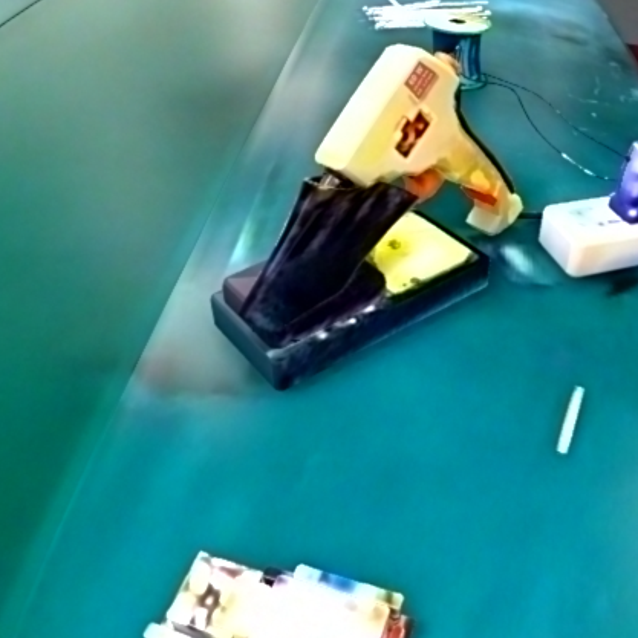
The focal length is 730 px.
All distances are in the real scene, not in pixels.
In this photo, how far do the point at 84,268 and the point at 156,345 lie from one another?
0.325 ft

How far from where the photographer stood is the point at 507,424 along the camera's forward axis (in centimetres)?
32.4

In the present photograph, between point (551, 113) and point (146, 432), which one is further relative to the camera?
point (551, 113)

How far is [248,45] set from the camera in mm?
743

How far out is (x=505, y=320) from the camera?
1.243 feet

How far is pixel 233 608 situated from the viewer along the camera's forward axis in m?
0.238

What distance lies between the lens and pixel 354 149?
0.326 m

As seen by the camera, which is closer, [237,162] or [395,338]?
[395,338]

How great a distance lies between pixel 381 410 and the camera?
333 mm

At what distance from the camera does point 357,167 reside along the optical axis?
1.087ft

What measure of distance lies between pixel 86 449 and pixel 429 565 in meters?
0.167

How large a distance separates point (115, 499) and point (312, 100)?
0.416 m

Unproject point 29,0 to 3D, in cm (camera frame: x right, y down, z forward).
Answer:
(-45.1, -52.1, 102.9)

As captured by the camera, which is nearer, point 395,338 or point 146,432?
point 146,432

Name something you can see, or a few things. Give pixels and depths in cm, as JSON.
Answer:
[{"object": "black soldering gun stand", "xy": [326, 283], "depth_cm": 34.2}, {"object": "yellow soldering gun", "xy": [392, 126], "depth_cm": 33.3}]

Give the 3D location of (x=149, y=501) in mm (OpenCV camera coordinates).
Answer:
(-73, 77, 298)

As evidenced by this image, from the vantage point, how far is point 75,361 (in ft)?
1.221

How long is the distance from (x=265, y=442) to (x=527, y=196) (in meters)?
0.266
